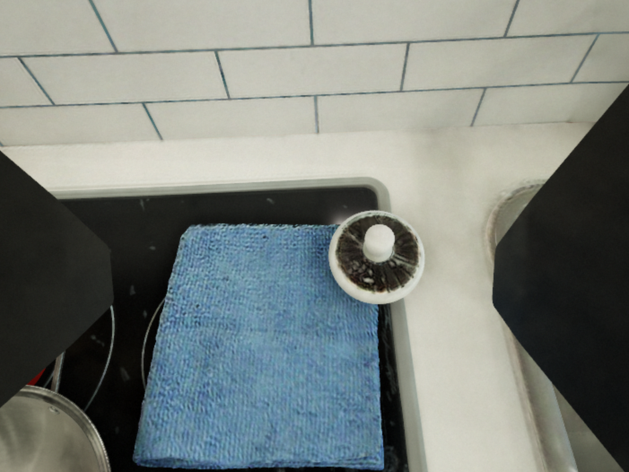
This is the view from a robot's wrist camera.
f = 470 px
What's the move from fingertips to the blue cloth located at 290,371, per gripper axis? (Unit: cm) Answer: Head 1.5 cm left, 9.3 cm down and 10.8 cm forward.
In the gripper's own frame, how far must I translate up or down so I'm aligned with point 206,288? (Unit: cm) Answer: The TCP, moving up or down in the gripper's own frame to center on point 206,288, needs to go 6.4 cm down.
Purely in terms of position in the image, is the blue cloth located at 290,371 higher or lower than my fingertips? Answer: The blue cloth located at 290,371 is lower in the image.
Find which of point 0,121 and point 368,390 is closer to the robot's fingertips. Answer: point 368,390
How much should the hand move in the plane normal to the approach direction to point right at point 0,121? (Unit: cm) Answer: To line the gripper up with point 0,121 in its own frame, it should move 19.1 cm left and 1.3 cm up.
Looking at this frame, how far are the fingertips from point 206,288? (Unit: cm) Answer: 15.9 cm away.
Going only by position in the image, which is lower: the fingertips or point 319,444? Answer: Point 319,444 is lower in the image.
